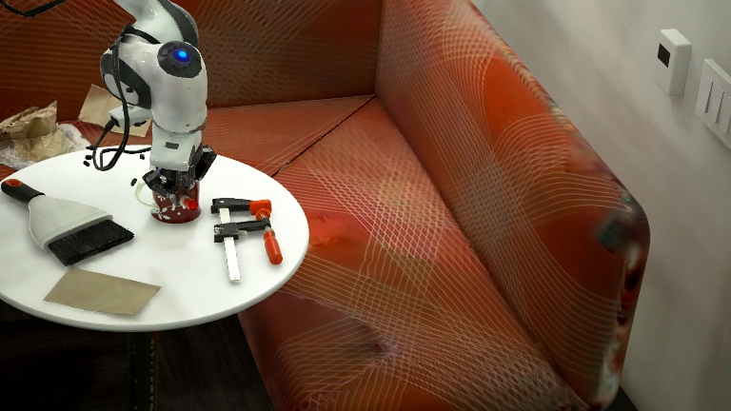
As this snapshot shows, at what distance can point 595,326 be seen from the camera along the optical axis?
3.269 m

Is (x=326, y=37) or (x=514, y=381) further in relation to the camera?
(x=326, y=37)

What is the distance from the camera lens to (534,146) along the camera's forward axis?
3.404 meters

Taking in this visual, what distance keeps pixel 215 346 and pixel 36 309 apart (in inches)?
48.42

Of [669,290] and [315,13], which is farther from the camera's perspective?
[315,13]

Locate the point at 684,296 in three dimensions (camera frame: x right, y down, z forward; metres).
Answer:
(0.642, 0.183, 3.579)

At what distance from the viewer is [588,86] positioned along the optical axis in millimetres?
3929

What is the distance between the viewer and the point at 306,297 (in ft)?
11.396

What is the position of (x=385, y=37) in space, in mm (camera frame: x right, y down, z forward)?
(48, -393, 4169)

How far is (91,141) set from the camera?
3.978 metres

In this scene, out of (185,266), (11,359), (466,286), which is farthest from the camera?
(11,359)

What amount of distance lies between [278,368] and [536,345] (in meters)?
0.493

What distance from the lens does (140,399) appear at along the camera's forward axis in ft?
10.877

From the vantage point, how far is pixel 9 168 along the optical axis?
3853 mm

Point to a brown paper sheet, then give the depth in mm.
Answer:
(75,285), 2983 mm

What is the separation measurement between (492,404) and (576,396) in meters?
0.170

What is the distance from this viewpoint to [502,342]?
11.096ft

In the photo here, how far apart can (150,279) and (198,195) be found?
0.740ft
